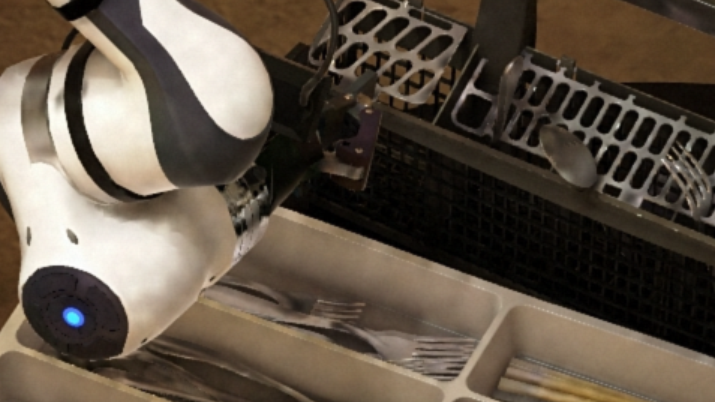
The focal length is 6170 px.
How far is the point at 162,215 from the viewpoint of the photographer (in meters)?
3.68

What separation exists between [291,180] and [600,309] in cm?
28.6

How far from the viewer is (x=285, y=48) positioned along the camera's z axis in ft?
17.20

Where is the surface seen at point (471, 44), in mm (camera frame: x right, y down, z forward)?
(73, -101, 3980)

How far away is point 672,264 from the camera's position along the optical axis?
3.92 m

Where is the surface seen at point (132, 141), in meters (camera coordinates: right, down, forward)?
(-0.131, -0.035, 3.609)

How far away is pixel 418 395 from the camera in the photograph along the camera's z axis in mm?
3915

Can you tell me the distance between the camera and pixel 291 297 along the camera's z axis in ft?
13.15

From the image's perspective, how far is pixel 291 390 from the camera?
3.94 m

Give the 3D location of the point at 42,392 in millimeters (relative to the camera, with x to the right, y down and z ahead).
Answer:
(-200, 121, 3918)

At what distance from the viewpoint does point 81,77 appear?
3628 millimetres

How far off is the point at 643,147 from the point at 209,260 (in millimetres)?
353

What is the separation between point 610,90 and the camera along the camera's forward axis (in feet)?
12.97

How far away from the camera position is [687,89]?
4174 millimetres
